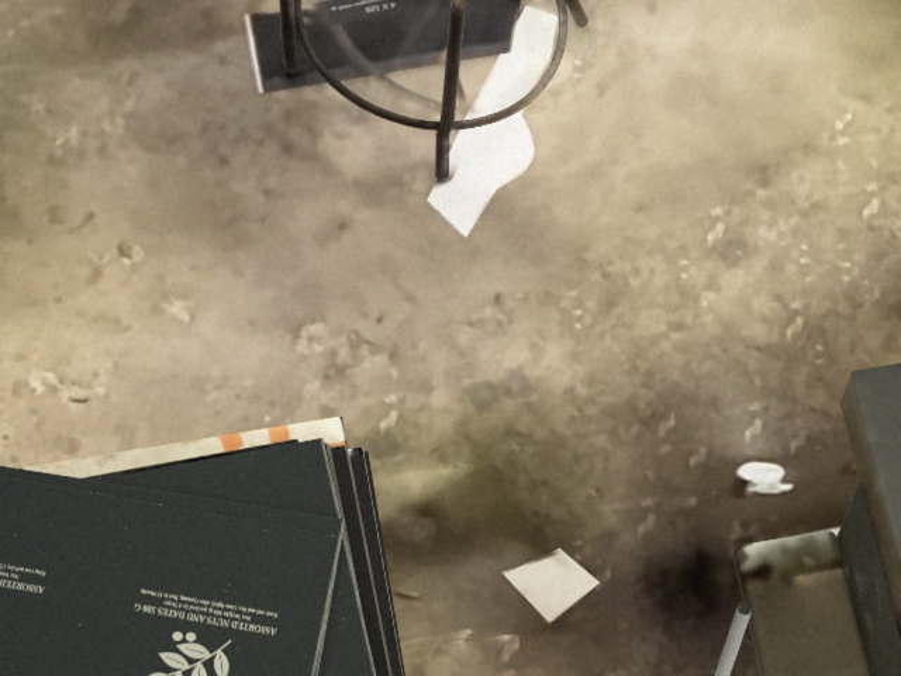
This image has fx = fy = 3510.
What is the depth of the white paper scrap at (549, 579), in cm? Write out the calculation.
Real size ~ 8.9 cm
Edge pixels: (527, 600), (572, 559)
Size in pixels = sqrt((572 - 527)**2 + (600 - 559)**2) = 61 px
Depth = focal length * real size / size in pixels = 3510 * 8.9 / 61 = 512.1 cm
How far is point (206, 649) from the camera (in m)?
4.004
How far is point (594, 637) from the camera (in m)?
4.959
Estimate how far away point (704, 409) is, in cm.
510.5
